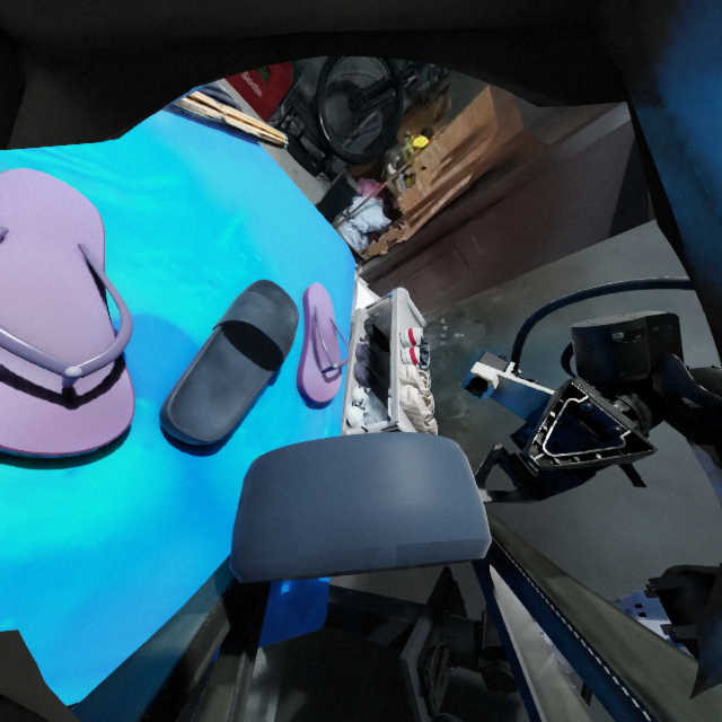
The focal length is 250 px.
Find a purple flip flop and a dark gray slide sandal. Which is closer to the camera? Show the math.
Purple flip flop: pixel (317, 339), depth: about 45.3 cm
Dark gray slide sandal: pixel (329, 498), depth: about 5.2 cm
Depths: 5.2 < 45.3
Closer: dark gray slide sandal
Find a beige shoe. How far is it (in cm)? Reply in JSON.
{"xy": [406, 402], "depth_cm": 71.8}
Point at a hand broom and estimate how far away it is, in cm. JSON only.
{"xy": [261, 133], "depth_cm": 53.1}
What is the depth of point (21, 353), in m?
0.16
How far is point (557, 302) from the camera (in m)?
0.25
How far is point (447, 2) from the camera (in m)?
0.01
